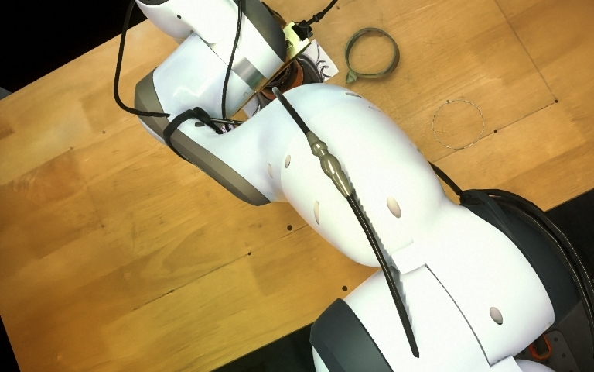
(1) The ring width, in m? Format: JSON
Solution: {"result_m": 0.09}
